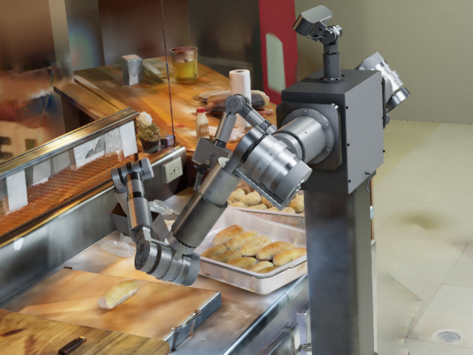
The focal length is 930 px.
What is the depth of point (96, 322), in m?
2.461
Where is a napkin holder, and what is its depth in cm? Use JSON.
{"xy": [131, 66], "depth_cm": 472.7}
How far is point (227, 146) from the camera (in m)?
3.590
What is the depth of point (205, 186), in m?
2.124
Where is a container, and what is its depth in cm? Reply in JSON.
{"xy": [184, 56], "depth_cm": 473.4}
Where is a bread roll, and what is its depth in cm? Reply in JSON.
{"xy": [125, 293], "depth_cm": 255.3}
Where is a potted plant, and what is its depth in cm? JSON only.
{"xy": [144, 123], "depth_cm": 350.2}
